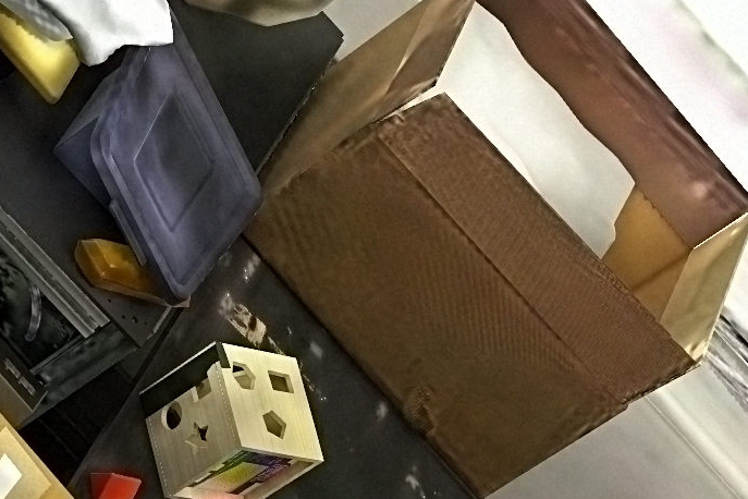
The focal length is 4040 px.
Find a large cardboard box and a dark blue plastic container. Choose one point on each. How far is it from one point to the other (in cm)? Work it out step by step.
Large cardboard box: pixel (483, 320), depth ≈ 518.8 cm
Dark blue plastic container: pixel (156, 140), depth ≈ 496.0 cm
Offset across the image ≈ 47.5 cm
Depth offset = 518.8 - 496.0 = 22.8 cm
Total distance = sqrt(offset across the image^2 + depth offset^2) = sqrt(47.5^2 + 22.8^2) = 52.7 cm
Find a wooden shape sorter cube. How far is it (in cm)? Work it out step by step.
Location: (235, 465)
Edges: (151, 446), (308, 404)
Apparent size = sqrt((308 - 151)^2 + (446 - 404)^2) = 163 px
Real size ≈ 19.9 cm
Depth = focal length * real size / apparent size = 4040 * 19.9 / 163 = 493.2 cm
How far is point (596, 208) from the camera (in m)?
5.373
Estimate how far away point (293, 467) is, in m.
4.920
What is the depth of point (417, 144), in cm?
507.5
